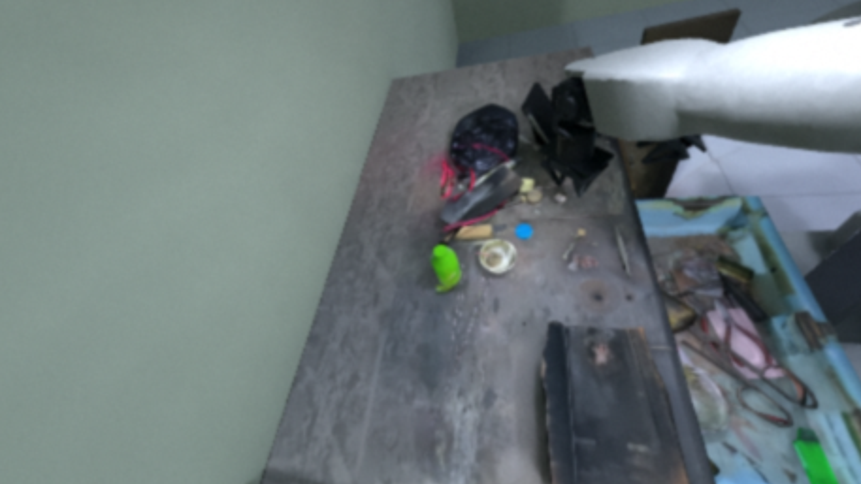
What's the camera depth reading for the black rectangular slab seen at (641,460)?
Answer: 43.2 cm.
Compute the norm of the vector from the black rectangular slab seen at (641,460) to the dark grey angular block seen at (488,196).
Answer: 46.1 cm.
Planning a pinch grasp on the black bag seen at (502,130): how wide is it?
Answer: 18.8 cm.
